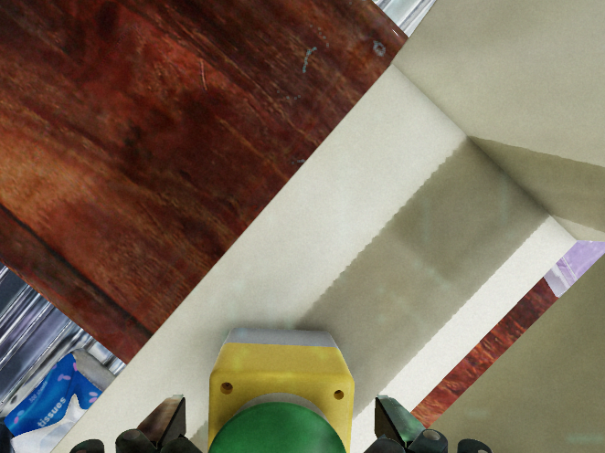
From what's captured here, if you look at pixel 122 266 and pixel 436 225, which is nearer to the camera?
pixel 436 225

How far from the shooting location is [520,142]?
199 mm

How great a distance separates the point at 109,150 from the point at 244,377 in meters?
0.437

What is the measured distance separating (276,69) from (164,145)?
186mm

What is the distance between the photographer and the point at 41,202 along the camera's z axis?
0.454 m

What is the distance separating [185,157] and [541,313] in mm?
564

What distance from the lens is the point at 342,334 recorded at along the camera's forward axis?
0.220 meters

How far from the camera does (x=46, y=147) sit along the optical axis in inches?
17.90

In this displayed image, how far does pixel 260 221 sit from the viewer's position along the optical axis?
8.47 inches

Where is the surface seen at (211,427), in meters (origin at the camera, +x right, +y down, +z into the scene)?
(-0.043, 0.095, 0.146)

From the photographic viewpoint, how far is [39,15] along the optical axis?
454 mm

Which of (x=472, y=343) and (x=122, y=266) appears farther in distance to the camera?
(x=122, y=266)

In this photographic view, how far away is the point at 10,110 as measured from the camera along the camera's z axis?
45.0 cm

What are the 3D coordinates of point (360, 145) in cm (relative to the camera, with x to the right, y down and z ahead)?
(3.4, -4.9, 22.0)

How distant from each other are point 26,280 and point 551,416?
23.34 inches

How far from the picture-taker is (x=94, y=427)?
8.11 inches

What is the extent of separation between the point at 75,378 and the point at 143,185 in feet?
0.939

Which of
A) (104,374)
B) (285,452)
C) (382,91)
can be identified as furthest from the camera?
(104,374)

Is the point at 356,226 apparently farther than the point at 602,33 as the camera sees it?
Yes

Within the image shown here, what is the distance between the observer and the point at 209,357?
0.697 feet

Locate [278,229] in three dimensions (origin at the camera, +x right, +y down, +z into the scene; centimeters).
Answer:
(-1.7, 0.4, 21.6)

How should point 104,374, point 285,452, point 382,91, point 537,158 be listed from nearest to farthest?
point 285,452, point 537,158, point 382,91, point 104,374

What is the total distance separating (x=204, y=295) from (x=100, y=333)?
36.1cm
